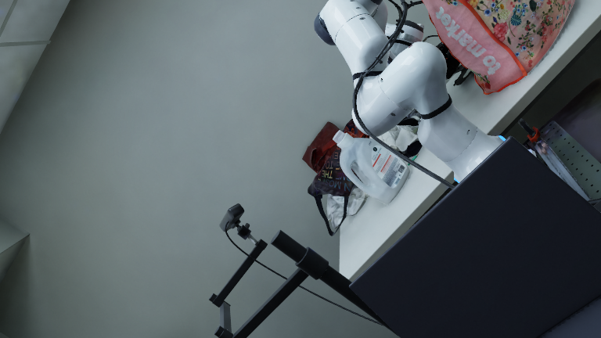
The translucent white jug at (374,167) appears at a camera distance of 158 centimeters.
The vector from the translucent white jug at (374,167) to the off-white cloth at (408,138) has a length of 24 centimeters.
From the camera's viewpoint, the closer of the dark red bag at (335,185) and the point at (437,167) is the point at (437,167).
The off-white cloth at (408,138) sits 172 centimeters from the camera.
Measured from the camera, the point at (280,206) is 224 centimeters away.
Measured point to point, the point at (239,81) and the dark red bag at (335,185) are 69 centimeters apart.
